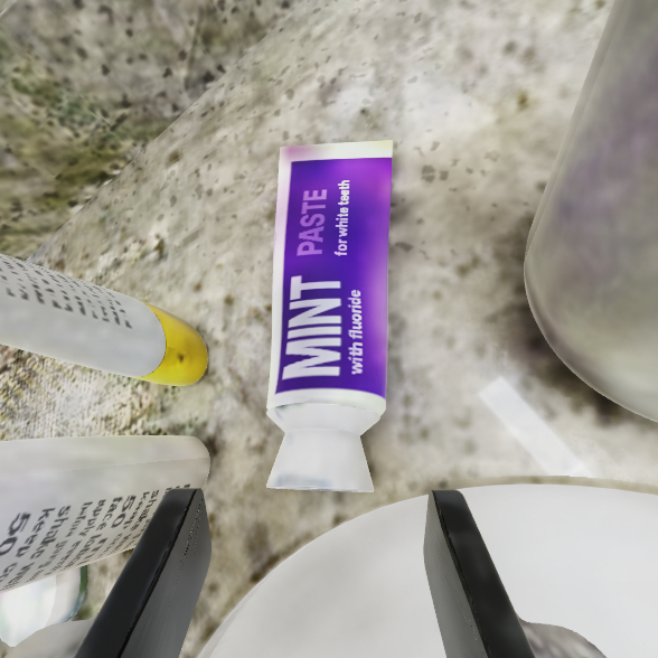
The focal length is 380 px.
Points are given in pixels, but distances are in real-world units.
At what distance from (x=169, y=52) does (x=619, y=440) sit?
25.8 cm

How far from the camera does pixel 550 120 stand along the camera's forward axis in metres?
0.145

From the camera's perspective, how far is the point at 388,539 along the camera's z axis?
0.696 ft

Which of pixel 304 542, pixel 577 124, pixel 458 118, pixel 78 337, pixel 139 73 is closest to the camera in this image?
pixel 577 124

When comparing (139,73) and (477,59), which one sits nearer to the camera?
(477,59)

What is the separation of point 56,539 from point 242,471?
62 millimetres

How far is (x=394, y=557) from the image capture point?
0.712 ft

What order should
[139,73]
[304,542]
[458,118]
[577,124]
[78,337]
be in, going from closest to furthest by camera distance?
1. [577,124]
2. [78,337]
3. [304,542]
4. [458,118]
5. [139,73]

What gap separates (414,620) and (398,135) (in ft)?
0.854

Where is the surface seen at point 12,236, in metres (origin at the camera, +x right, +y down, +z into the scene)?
(-0.183, -0.054, 0.222)

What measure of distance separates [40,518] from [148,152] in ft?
0.661

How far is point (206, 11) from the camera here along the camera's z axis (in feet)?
0.631

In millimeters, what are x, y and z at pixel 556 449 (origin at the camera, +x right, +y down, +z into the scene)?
(70, 37, 116)

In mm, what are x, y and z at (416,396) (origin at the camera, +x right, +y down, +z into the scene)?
(31, 24, 135)

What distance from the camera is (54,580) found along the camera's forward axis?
0.148 metres

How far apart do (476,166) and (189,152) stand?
152 millimetres

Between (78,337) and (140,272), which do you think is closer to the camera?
(78,337)

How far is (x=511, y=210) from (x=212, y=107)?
17.4 cm

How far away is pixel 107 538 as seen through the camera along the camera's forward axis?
0.118 metres

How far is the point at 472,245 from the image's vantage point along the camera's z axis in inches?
5.59

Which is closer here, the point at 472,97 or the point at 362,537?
the point at 472,97

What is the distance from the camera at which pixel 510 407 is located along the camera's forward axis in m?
0.123

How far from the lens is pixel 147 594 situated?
61 millimetres
